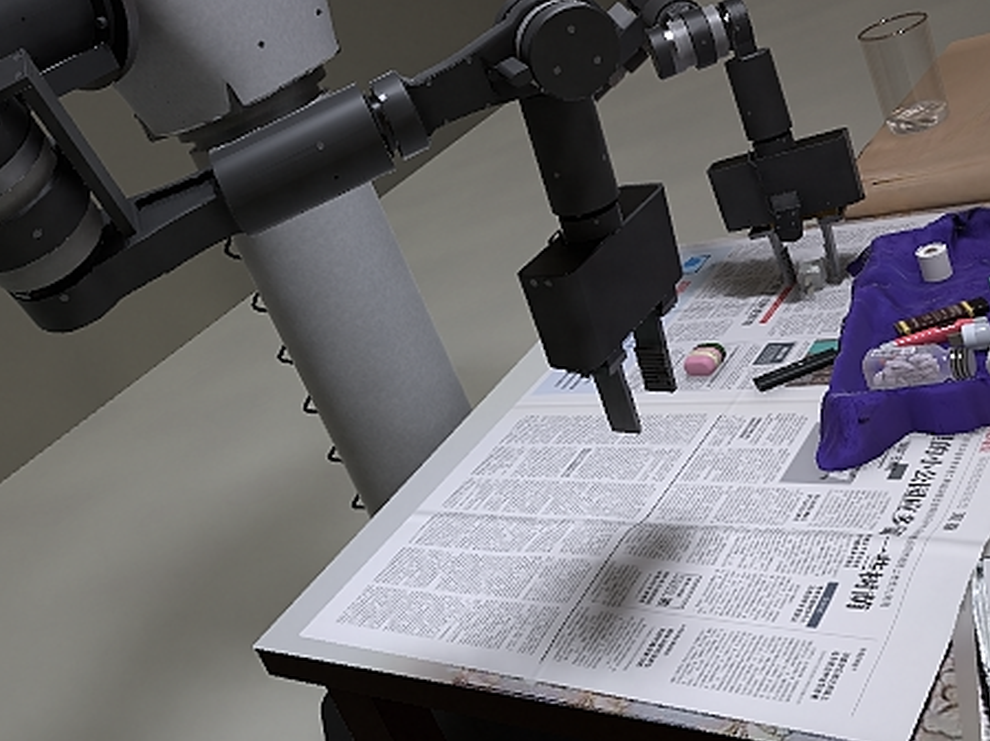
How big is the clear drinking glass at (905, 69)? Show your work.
Physical size ≈ 15.1 cm
Edge pixels: (889, 18), (925, 129)
Apparent size = √((925 - 889)² + (129 - 18)²) = 117 px
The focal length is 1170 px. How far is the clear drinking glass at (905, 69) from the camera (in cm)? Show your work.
Distance = focal length × physical size / apparent size = 1170 × 15.1 / 117 = 151.0 cm
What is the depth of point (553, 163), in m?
0.78
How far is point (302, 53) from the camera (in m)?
1.26
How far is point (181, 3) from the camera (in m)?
1.17
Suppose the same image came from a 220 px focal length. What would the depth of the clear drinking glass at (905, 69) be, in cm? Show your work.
Distance = focal length × physical size / apparent size = 220 × 15.1 / 117 = 28.4 cm
